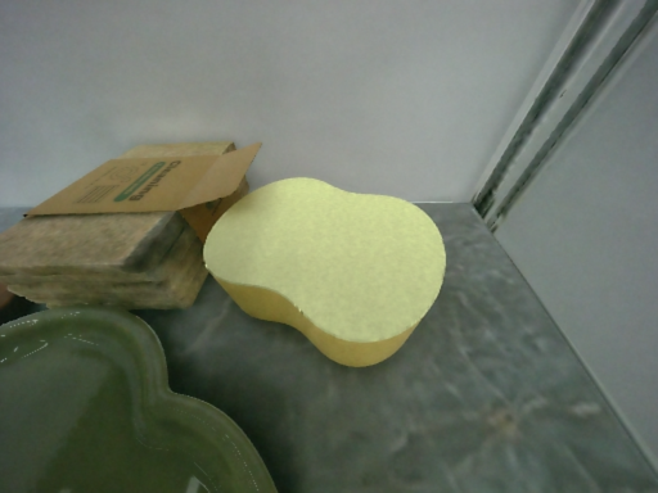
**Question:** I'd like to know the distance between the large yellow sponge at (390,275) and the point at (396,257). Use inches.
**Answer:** 0.5

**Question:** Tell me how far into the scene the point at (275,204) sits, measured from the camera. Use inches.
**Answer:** 5.5

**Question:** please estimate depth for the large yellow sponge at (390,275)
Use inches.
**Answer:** 3.9

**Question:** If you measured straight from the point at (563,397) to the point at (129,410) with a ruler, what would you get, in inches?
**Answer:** 8.5

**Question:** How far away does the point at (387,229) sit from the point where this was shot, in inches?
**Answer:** 4.7

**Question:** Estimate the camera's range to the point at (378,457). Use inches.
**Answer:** 3.6

